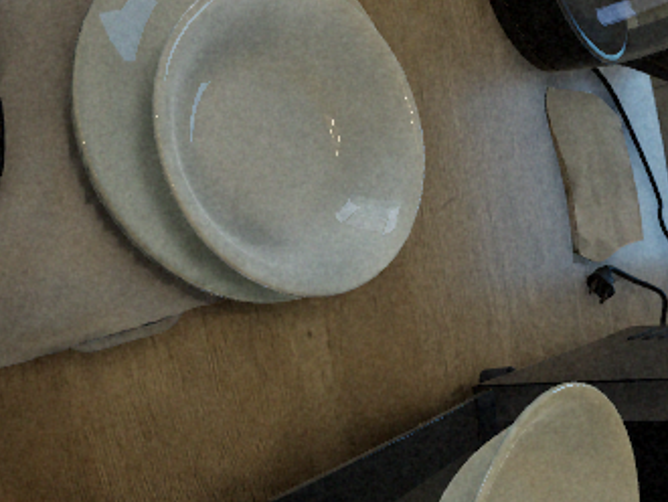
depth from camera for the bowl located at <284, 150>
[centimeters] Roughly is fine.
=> 27 cm
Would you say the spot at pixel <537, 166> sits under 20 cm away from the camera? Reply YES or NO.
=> NO
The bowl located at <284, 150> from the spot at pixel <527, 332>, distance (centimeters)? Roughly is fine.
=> 23 cm
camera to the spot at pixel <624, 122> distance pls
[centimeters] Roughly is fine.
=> 56 cm
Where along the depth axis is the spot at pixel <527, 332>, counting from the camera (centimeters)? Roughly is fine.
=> 41 cm
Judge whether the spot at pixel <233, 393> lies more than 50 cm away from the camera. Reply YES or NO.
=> NO
